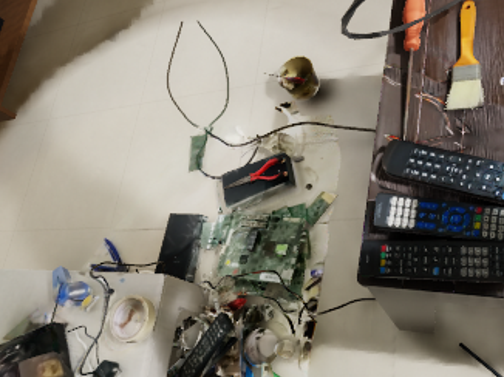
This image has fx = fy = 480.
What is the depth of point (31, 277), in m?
1.084
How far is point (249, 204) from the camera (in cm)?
111.6
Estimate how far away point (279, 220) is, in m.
1.050
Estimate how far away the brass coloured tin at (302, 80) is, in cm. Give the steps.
Actual span: about 10.6 cm
Edges: (284, 62), (315, 93)
Span in the image = sqrt((315 - 284)^2 + (93 - 62)^2) = 44 px
Distance = focal length * actual span / span in the image = 480 * 10.6 / 44 = 115.6 cm
